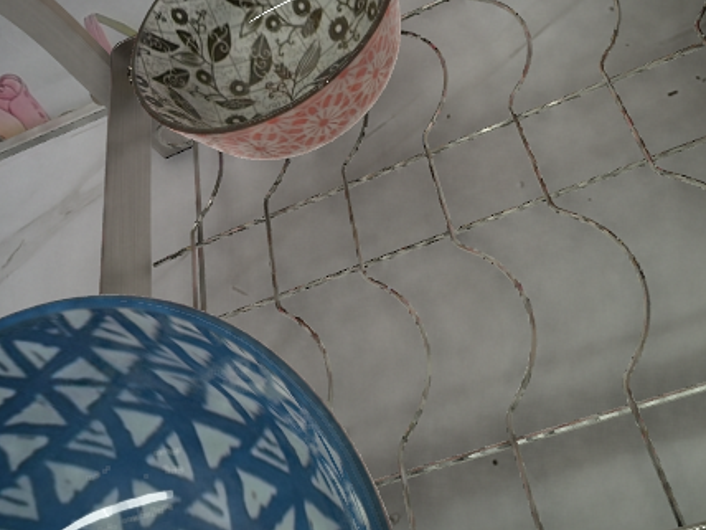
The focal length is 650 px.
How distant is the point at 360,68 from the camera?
227 millimetres

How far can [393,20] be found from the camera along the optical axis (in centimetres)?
23.6

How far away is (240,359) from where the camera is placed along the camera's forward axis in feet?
0.366

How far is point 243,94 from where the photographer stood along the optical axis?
0.299 metres

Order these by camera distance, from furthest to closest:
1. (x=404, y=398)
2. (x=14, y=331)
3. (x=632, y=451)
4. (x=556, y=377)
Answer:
(x=404, y=398) → (x=556, y=377) → (x=632, y=451) → (x=14, y=331)

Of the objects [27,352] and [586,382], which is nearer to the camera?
[27,352]

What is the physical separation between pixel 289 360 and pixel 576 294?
0.130 m

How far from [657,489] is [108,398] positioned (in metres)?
0.181

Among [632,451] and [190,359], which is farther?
[632,451]

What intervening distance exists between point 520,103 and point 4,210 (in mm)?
335

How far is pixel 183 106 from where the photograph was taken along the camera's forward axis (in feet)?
0.907

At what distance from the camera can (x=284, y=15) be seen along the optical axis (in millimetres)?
303

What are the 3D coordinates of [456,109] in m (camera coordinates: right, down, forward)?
(0.052, -0.078, 0.324)

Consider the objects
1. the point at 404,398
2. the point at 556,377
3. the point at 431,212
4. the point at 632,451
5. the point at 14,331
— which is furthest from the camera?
the point at 431,212

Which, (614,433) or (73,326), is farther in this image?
(614,433)

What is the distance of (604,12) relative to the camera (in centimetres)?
31.3

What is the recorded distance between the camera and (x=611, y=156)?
0.916 ft

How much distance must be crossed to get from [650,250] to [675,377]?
0.170ft

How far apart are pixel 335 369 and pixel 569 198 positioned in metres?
0.126

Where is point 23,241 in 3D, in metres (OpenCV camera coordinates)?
(-0.202, -0.015, 0.415)

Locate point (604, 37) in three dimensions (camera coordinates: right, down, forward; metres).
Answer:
(0.122, -0.110, 0.307)

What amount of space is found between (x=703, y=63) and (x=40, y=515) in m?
0.296

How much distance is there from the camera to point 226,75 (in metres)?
0.301
